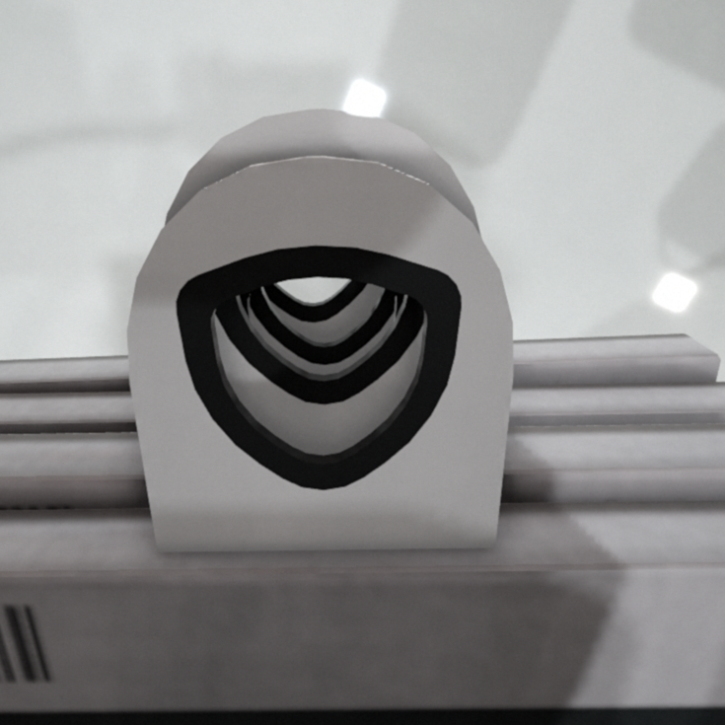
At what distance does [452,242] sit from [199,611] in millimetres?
29

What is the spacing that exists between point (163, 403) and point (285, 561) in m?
0.01

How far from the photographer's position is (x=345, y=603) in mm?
42

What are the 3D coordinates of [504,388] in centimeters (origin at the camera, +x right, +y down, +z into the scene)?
(0.8, 0.2, 3.9)

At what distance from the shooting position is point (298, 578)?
41 millimetres

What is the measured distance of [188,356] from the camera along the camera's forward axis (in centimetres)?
3.7

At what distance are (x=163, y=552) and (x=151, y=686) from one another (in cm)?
1.0

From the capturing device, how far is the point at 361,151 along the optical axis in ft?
0.14

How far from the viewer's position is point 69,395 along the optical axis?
0.228ft

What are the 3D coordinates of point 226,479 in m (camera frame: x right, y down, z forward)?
(-0.009, 0.008, 0.041)

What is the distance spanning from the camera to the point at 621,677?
0.04 m

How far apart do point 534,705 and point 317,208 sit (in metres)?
0.04

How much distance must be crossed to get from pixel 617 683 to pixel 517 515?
0.01 metres

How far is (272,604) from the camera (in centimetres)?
4.1

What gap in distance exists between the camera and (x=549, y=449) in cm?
5.2

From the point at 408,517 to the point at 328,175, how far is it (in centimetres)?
2.2

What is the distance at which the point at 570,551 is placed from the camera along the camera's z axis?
4.3cm

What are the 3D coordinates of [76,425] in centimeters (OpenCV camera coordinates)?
(-2.9, 0.6, 6.3)
